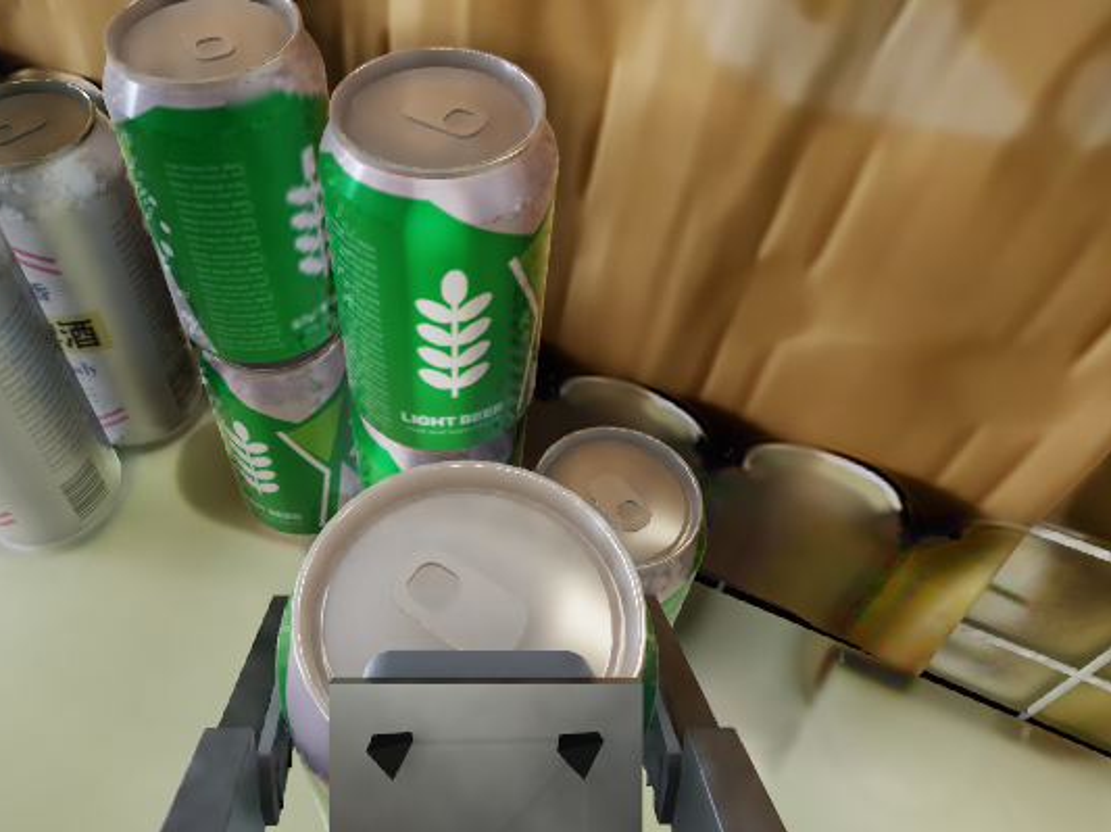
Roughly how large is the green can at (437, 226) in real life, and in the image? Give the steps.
Physical span ≈ 11.6 cm
Endpoints: (437, 45), (437, 449)
Span in the image = 449 - 45 = 404 px
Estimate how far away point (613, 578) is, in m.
0.147
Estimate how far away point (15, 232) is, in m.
0.326
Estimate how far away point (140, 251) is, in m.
0.364
